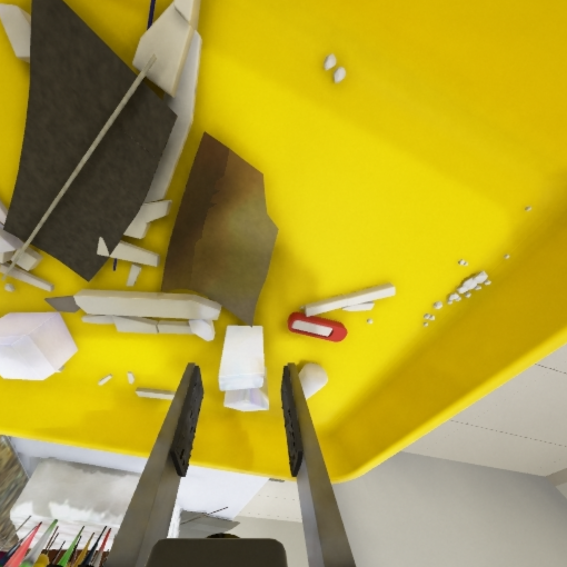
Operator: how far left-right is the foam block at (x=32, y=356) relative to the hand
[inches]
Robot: Left 4.7 inches
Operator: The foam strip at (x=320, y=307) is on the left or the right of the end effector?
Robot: Right
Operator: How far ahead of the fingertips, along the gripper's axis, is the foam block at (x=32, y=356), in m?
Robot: 0.007 metres
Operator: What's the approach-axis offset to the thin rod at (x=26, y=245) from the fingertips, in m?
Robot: 0.024 metres
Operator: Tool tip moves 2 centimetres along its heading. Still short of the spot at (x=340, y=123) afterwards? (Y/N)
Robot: Y
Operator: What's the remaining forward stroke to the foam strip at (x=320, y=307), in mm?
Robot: 26 millimetres
